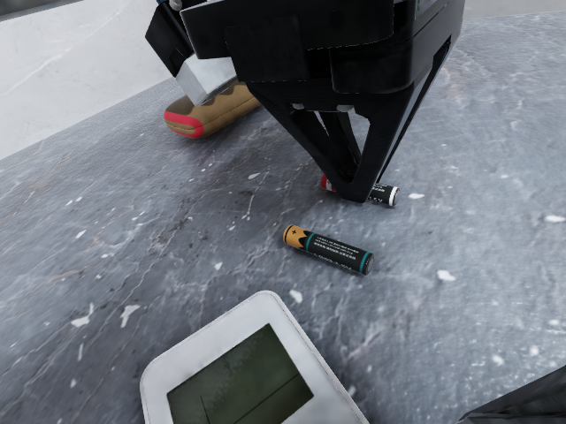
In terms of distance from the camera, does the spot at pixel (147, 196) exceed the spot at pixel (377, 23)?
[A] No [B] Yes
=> B
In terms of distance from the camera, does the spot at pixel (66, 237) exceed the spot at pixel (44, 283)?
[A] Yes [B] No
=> A
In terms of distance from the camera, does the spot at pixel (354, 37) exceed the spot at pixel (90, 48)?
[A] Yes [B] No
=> B
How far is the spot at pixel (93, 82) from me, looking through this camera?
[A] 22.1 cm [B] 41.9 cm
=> B
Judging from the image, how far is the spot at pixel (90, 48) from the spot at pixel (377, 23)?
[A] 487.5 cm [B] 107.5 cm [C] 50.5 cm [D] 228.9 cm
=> C
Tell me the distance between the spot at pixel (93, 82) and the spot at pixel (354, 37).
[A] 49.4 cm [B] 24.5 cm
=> A
